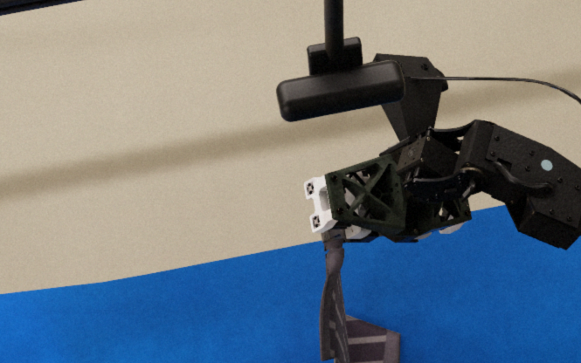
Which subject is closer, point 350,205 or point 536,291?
point 350,205

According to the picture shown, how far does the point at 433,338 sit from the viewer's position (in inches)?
110.05

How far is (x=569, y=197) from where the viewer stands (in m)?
2.287

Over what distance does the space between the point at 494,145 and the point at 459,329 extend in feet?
1.778

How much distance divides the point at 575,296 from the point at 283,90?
863mm

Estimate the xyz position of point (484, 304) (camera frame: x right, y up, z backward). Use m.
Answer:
(0.197, -0.125, -2.806)

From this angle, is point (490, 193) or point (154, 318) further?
point (154, 318)

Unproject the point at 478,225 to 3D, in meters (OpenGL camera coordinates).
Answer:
(0.193, -0.045, -2.835)

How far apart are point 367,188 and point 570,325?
0.509 meters

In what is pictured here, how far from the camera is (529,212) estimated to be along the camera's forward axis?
228.8 cm

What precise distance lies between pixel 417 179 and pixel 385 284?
0.518 metres

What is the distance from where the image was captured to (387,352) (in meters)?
2.786

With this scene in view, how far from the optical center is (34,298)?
2818 millimetres

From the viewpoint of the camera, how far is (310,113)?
2019 mm

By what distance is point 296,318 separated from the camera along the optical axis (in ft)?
9.204

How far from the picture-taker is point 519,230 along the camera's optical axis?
230.2 cm

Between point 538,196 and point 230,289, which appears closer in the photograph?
point 538,196

